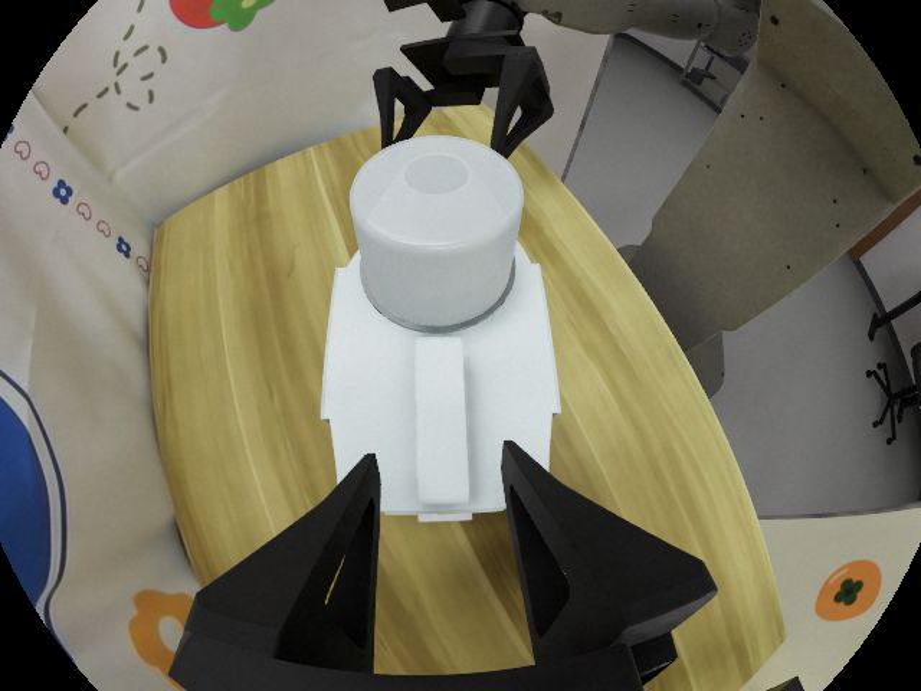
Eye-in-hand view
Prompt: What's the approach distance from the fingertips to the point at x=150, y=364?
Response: 21.1 cm.

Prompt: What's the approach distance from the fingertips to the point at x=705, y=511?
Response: 6.7 cm.

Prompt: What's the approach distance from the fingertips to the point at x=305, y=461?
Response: 13.7 cm.

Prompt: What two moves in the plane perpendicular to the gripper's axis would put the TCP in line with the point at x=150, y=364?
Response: 36.6 cm left and 7.4 cm down.

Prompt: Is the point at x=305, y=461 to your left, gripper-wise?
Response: Yes.

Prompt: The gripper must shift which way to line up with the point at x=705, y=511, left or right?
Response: Right.

